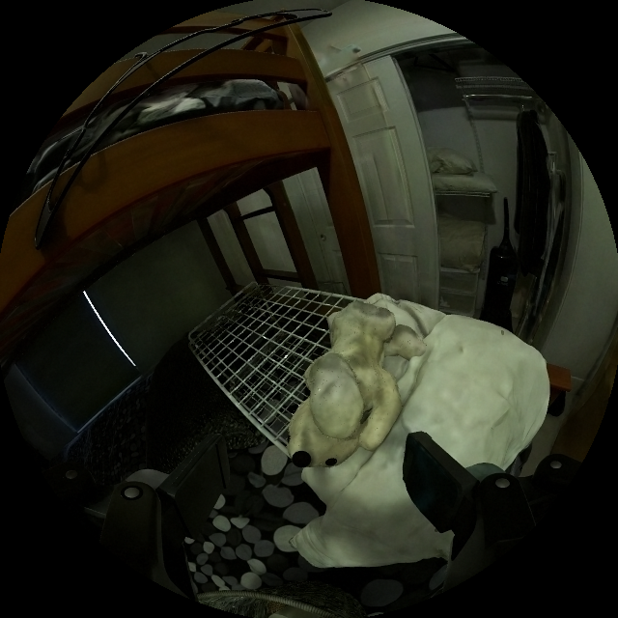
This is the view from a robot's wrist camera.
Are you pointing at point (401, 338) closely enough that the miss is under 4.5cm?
No
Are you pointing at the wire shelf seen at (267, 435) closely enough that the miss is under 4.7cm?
No
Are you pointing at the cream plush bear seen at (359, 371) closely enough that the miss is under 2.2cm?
No
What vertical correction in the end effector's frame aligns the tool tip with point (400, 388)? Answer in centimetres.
Down 1.0cm
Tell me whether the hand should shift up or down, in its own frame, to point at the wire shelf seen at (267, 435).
Down
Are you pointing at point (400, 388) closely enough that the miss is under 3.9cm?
No
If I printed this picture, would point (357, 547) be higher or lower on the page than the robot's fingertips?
Lower
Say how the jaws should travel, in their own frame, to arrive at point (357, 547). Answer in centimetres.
Right 4.3cm, down 16.1cm and forward 4.6cm
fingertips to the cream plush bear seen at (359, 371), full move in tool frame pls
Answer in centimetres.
Right 4.2cm, up 1.1cm and forward 10.7cm
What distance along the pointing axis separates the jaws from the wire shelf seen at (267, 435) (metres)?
0.145m
